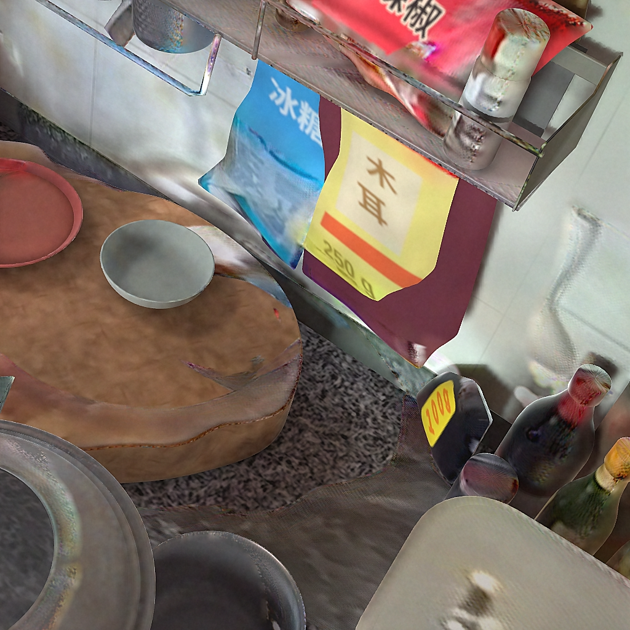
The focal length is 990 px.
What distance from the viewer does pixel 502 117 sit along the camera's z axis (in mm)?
806

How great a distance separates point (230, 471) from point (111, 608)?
36.4 centimetres

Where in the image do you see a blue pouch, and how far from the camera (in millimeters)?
[272, 186], 1088 millimeters

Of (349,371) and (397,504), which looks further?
(349,371)

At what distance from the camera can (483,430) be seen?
1091mm

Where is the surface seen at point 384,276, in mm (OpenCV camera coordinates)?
(74, -41, 1058)

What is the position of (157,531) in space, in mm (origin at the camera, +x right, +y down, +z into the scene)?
(-166, 229, 1048)

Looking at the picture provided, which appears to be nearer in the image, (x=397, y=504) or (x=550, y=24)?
(x=550, y=24)

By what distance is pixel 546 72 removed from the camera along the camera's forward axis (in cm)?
88.2

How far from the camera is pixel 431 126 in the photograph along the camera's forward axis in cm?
86.3

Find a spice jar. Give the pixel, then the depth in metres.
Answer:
(496, 77), 0.782 metres

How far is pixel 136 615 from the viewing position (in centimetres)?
78.5

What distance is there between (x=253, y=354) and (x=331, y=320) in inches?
5.97

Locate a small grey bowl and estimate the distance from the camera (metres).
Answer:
(159,250), 1.199 metres

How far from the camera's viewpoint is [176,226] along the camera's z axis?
1.194m

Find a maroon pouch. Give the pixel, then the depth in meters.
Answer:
(416, 336), 1.085 meters

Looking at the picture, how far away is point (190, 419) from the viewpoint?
3.467 ft

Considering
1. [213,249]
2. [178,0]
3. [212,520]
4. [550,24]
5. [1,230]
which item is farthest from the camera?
[213,249]

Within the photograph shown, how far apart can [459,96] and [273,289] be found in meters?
0.437

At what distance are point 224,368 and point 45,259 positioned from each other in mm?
252

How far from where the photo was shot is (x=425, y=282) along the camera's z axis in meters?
1.041
